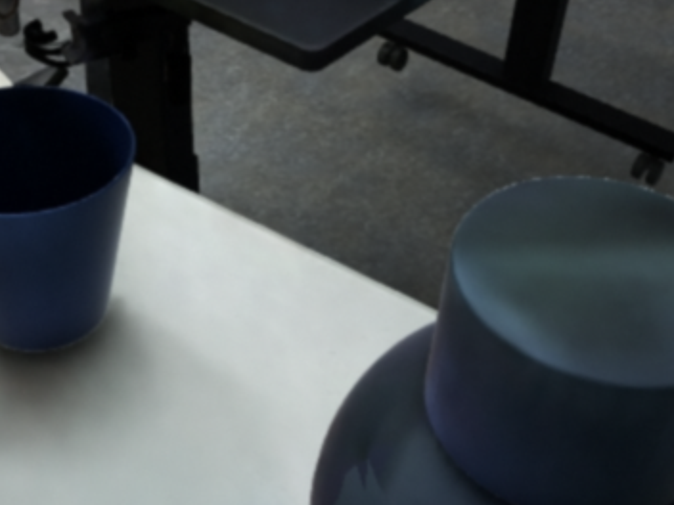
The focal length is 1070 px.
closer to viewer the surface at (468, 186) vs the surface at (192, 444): surface at (192, 444)
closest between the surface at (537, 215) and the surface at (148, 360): surface at (537, 215)
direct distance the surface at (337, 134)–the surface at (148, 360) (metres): 1.684
